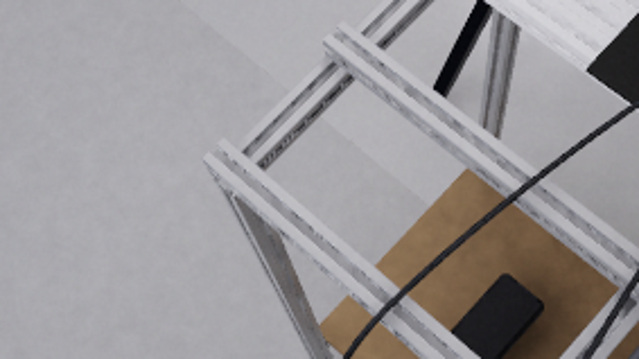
Where along the depth axis is the spot at pixel <414, 269>, counting from the camera? Tell me briefly.
Depth: 1.128 meters.
From this vantage point, how far off is the spot at pixel <430, 240>? Tell me briefly.
Depth: 1.139 meters.
Let me know whether the spot at pixel <461, 321> is farther from the camera than 0.54 meters.
yes
